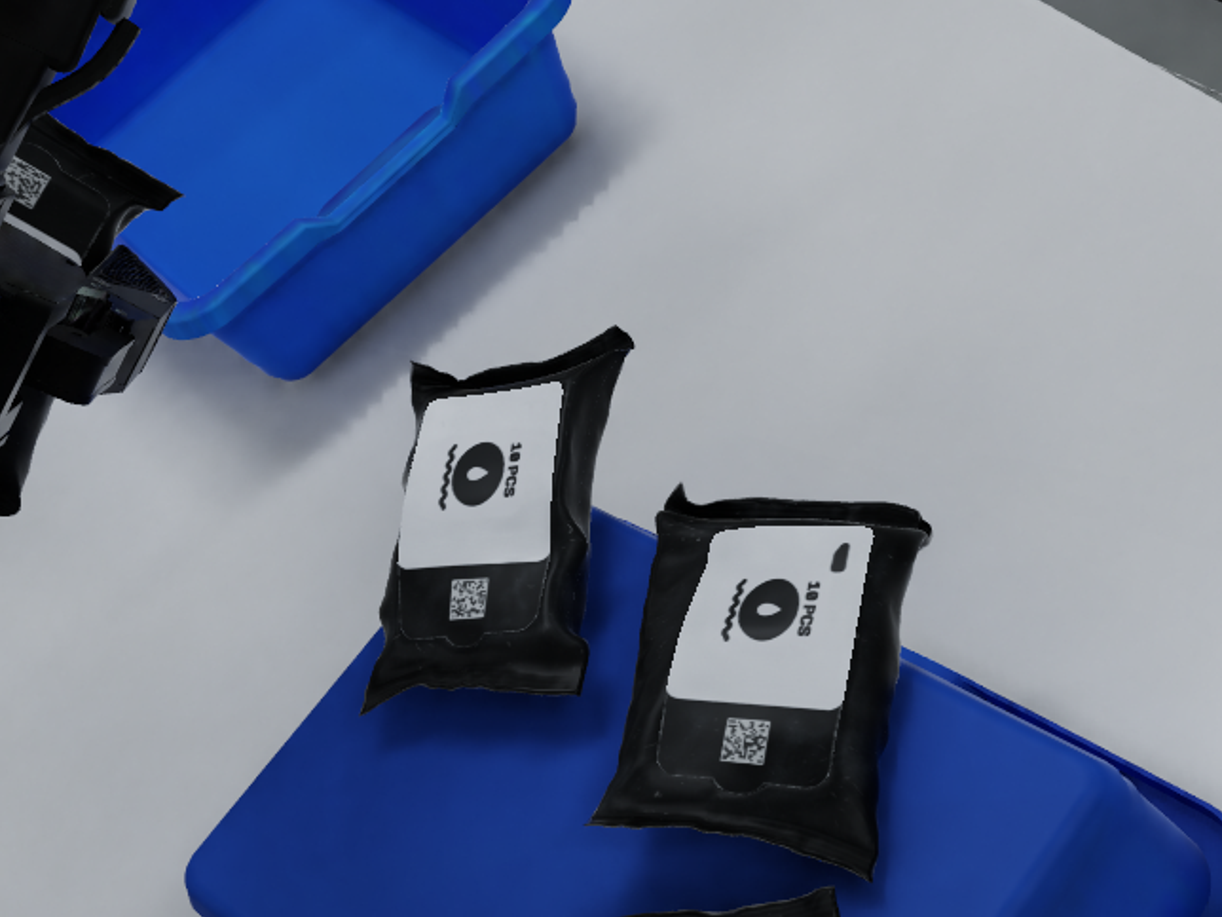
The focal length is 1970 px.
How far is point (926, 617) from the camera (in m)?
0.716
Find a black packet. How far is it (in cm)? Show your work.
Location: (765, 676)
Edge pixels: (639, 644), (895, 695)
Size in pixels = √((895 − 639)² + (695 − 644)²) = 261 px
Actual size ≈ 8.2 cm
Distance = focal length × actual size ÷ size in pixels = 1970 × 8.2 ÷ 261 = 61.9 cm
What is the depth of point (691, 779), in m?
0.583
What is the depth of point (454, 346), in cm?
88.6
